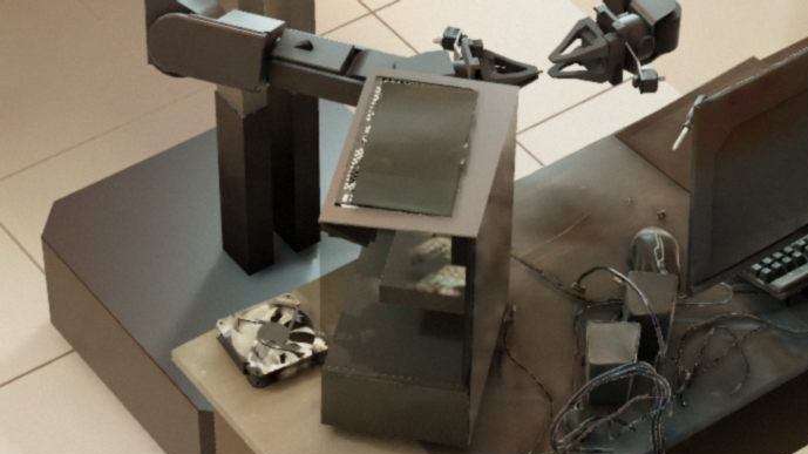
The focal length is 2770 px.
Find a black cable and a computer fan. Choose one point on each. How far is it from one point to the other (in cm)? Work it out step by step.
Black cable: at (576, 288), depth ≈ 382.4 cm
Computer fan: at (256, 363), depth ≈ 371.2 cm
Difference across the image ≈ 44.5 cm
Depth difference = 382.4 − 371.2 = 11.2 cm
Straight-line distance = √(difference across the image² + depth difference²) = √(44.5² + 11.2²) = 45.9 cm
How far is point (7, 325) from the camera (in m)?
4.835
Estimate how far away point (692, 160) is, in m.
3.583
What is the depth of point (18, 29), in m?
5.409
